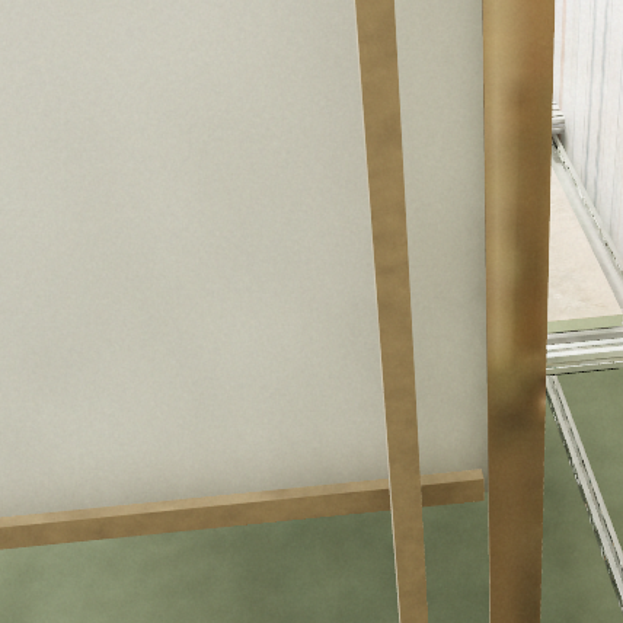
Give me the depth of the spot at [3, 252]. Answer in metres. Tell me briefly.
Roughly 1.41 metres.
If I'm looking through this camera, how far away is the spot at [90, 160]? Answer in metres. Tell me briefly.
It's 1.35 metres away.
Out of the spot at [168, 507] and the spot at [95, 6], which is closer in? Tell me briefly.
Should be the spot at [95, 6].
